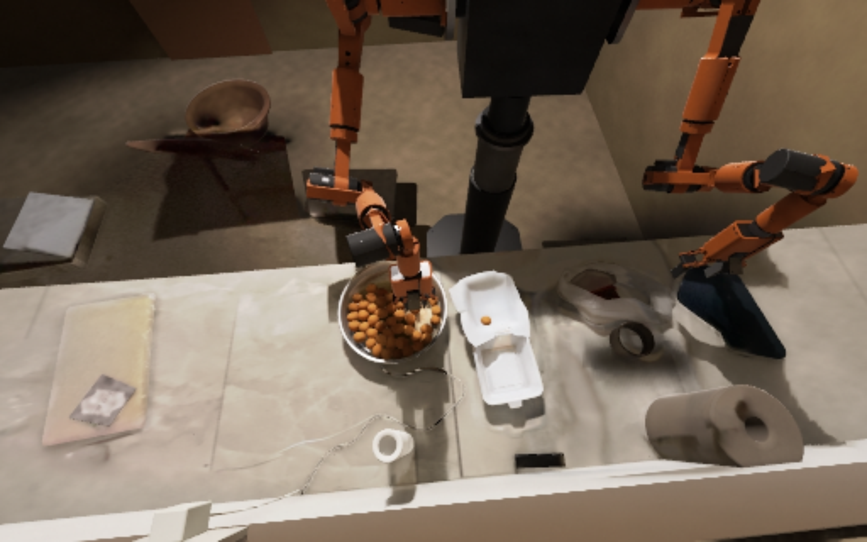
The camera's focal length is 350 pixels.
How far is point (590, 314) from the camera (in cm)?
86.4
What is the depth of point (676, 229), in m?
1.923
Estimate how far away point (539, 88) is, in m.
0.786
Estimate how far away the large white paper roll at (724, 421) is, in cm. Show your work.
Real size ≈ 13.0 cm
Edges: (724, 386), (724, 465)
Apparent size = 465 − 386 = 79 px
Depth = focal length × real size ÷ apparent size = 350 × 13.0 ÷ 79 = 57.6 cm
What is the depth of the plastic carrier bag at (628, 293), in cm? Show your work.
Real size ≈ 28.8 cm
Edges: (557, 293), (672, 293)
Apparent size = 672 − 557 = 115 px
Depth = focal length × real size ÷ apparent size = 350 × 28.8 ÷ 115 = 87.7 cm
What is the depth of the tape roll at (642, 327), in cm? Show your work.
Real size ≈ 9.7 cm
Edges: (613, 350), (649, 331)
Apparent size = √((649 − 613)² + (350 − 331)²) = 41 px
Depth = focal length × real size ÷ apparent size = 350 × 9.7 ÷ 41 = 82.8 cm
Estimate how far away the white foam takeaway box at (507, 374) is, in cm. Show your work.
Real size ≈ 17.2 cm
Edges: (496, 332), (517, 408)
Apparent size = √((517 − 496)² + (408 − 332)²) = 79 px
Depth = focal length × real size ÷ apparent size = 350 × 17.2 ÷ 79 = 76.2 cm
